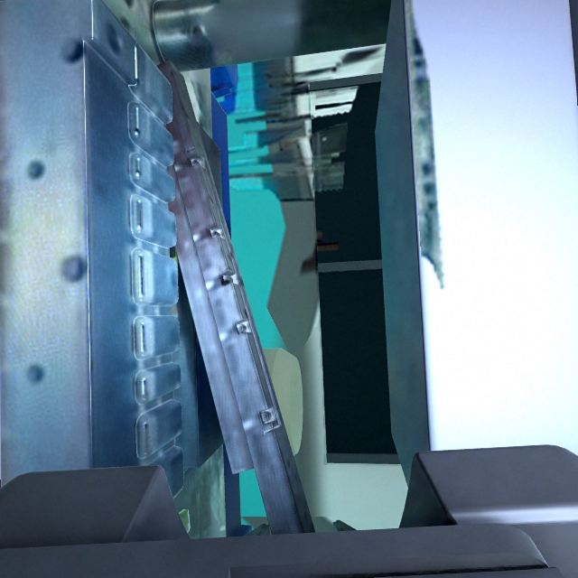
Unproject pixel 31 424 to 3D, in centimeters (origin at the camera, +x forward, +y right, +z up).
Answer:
(11.9, -7.5, -4.0)

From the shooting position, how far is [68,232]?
0.119 m

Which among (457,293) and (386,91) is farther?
(386,91)

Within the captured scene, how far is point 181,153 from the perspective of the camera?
0.177 metres

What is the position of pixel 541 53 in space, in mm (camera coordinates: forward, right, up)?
(100, 62, 58)

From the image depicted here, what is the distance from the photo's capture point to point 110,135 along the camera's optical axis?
0.133 m

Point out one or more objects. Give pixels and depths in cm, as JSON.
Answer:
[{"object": "grey slotted metal bar", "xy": [198, 239], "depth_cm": 16.8}]

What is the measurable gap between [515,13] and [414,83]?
29 millimetres

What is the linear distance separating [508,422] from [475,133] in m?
0.072

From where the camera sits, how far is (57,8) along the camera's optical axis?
123 millimetres

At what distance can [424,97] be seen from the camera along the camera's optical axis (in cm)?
10.4

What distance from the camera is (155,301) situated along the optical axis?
15.0cm

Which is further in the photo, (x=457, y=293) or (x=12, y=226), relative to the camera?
(x=12, y=226)

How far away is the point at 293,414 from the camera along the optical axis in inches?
29.15

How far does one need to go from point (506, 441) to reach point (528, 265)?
0.043 metres

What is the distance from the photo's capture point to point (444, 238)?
4.01 inches

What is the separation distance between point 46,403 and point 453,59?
14.6cm

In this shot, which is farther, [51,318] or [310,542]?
[51,318]
